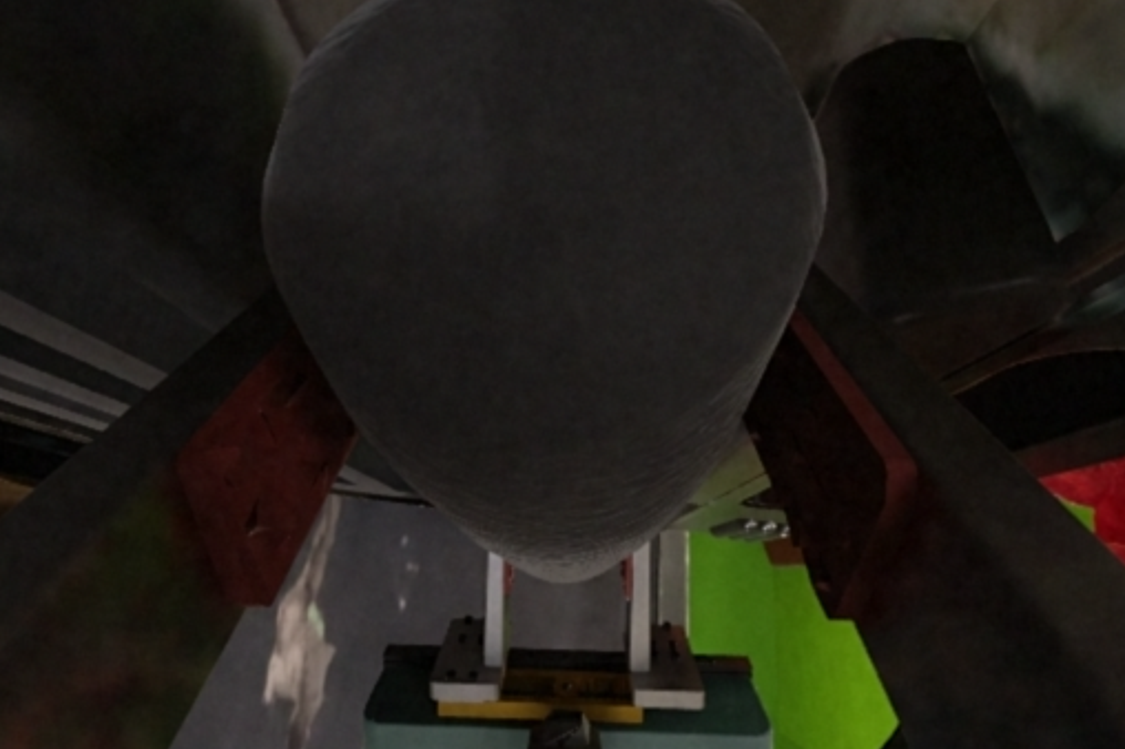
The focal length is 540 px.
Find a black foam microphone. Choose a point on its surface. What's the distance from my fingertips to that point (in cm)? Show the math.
Where the fingertips would meet: at (557, 298), depth ≈ 7.4 cm
Black foam microphone: at (539, 125), depth ≈ 3.2 cm
Ahead = object depth - fingertip depth = 3.2 - 7.4 = -4.2 cm
Right of the fingertips ≈ -0.1 cm
Down from the fingertips ≈ -0.9 cm
Distance = sqrt(ahead^2 + right^2 + down^2) = sqrt((-4.2)^2 + (-0.1)^2 + (-0.9)^2) = 4.3 cm
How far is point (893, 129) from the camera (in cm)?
6.2
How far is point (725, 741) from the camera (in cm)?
19.2
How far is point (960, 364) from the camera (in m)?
0.06
